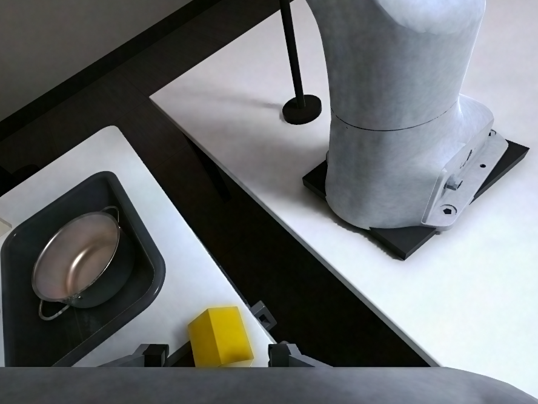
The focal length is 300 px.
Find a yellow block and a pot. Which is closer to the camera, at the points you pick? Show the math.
Yellow block: at (228, 336), depth ≈ 20.4 cm
Pot: at (66, 264), depth ≈ 40.8 cm
Depths: 20.4 < 40.8
Closer: yellow block
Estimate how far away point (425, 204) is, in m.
0.313
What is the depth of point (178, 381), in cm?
10.0
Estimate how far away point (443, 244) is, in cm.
33.6
